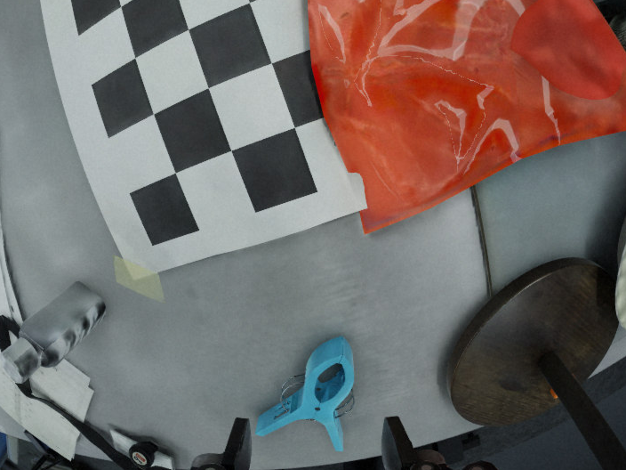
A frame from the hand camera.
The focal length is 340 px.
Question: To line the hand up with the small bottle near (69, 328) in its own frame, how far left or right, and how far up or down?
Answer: left: 18.0 centimetres and up: 2.0 centimetres

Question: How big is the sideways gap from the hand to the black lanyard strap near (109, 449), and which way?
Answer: left: 24.8 centimetres

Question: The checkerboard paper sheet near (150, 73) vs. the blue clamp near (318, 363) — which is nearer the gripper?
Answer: the blue clamp

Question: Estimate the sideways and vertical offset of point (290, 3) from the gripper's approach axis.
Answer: left: 1.5 centimetres and up: 22.6 centimetres

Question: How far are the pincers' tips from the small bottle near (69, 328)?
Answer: 18.8 centimetres

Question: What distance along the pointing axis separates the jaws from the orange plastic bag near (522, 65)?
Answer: 1.2 centimetres

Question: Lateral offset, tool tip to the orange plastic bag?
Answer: right: 11.7 centimetres

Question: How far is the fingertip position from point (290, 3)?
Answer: 22.8 centimetres

